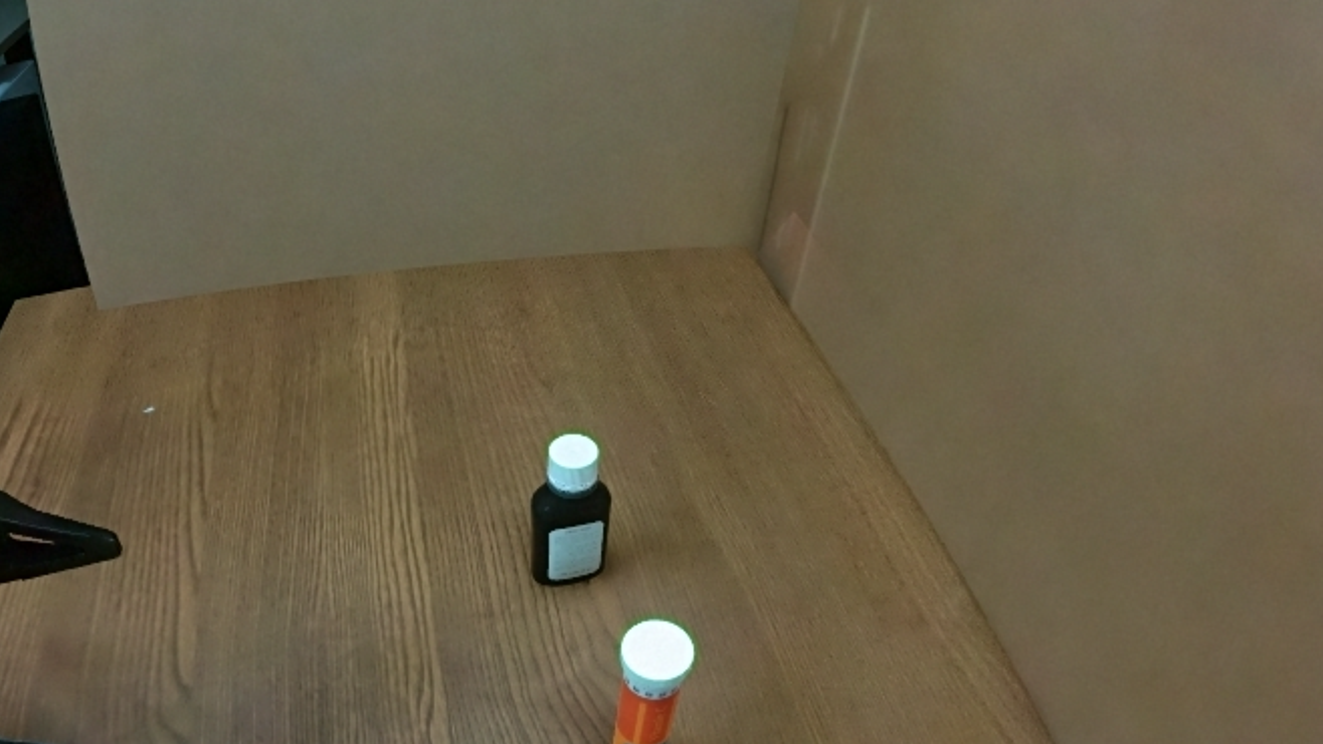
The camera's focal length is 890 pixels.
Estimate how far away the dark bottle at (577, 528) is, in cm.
55.2
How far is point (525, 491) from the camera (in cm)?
64.6
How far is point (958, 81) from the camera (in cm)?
55.8
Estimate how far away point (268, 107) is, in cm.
70.1
